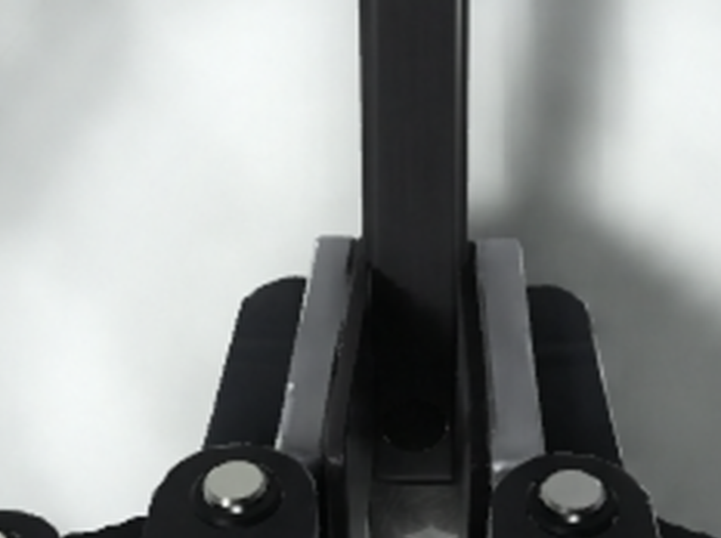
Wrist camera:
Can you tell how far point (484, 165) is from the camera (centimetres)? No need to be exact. Point (484, 165) is at a depth of 15 cm.
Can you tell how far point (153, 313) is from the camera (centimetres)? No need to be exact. Point (153, 313) is at a depth of 16 cm.
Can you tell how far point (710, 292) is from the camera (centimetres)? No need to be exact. Point (710, 292) is at a depth of 15 cm.
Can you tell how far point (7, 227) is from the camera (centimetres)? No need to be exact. Point (7, 227) is at a depth of 15 cm.
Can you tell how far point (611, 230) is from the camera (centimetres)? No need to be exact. Point (611, 230) is at a depth of 15 cm.
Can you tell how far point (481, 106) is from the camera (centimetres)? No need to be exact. Point (481, 106) is at a depth of 15 cm.
